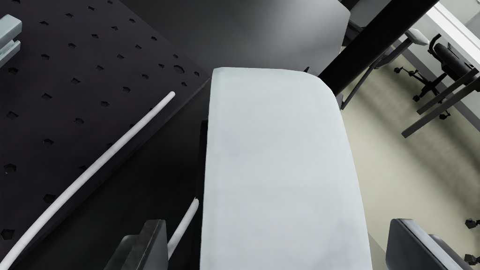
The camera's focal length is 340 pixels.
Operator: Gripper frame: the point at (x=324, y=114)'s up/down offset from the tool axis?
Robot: Shift 3.6 cm up to line up.
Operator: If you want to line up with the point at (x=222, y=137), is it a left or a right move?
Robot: The point at (x=222, y=137)? left.
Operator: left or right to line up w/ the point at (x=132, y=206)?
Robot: Confirmed: left.
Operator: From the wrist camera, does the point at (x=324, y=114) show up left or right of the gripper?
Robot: Right, I think.
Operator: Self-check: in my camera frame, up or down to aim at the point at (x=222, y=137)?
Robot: Needs to go up.
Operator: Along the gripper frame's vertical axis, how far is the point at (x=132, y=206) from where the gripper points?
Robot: Shift 3.0 cm down.
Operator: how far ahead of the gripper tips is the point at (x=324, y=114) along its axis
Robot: Approx. 4.6 cm.
